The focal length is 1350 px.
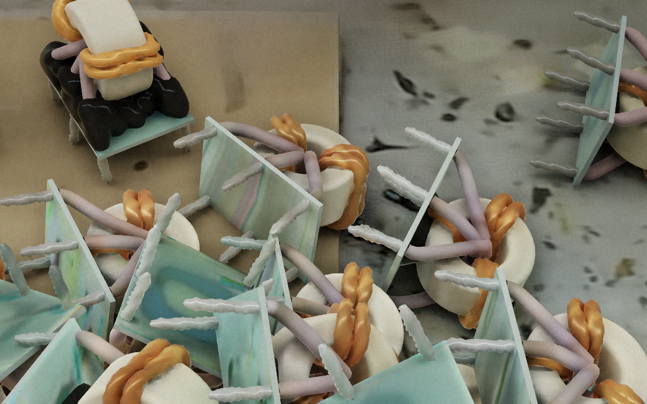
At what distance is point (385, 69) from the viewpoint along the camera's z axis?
14.04 inches

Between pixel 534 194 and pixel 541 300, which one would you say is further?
pixel 534 194

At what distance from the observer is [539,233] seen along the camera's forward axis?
32.2cm

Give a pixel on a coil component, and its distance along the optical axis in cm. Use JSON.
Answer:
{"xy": [102, 75], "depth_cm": 30.5}

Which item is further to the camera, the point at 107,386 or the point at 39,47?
the point at 39,47

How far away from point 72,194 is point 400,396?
10.7cm

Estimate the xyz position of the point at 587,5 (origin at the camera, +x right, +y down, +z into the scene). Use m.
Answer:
(0.073, -0.054, 0.373)

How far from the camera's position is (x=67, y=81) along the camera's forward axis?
31.7cm

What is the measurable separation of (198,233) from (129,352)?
0.057m

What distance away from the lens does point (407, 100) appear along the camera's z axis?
1.148ft

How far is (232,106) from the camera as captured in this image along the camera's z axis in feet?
1.130

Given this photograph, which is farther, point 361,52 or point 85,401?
point 361,52

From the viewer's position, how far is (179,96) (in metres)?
0.321

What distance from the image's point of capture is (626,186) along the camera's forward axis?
13.06 inches

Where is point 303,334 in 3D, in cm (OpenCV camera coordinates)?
(-0.4, 2.4, 24.0)

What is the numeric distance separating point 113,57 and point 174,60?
0.051m

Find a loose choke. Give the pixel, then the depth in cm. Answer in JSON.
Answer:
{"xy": [284, 165], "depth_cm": 30.5}

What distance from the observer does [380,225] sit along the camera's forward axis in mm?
324

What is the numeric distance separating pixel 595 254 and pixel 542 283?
0.016 meters
